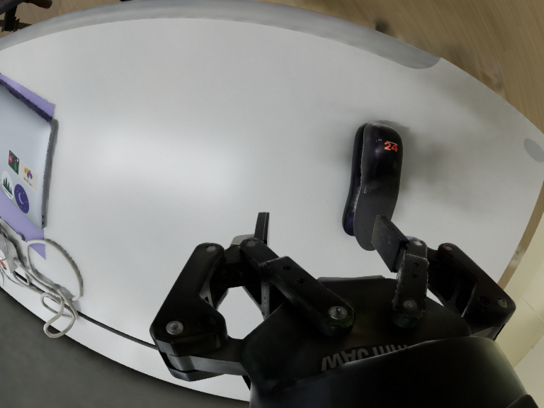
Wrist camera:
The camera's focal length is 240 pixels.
The black stapler at (379, 151) and pixel (146, 120) are 0.259 m apart.
Measured in 3D, the distance from pixel (437, 98) to the white power strip at (12, 263) is 0.864 m.
The range from the camera to pixel (18, 159) is 0.260 m.
The 3D distance between pixel (154, 304) and pixel (291, 190) comes to 0.303 m.
The z-distance from the camera to the black stapler at (379, 151) is 0.209 m.
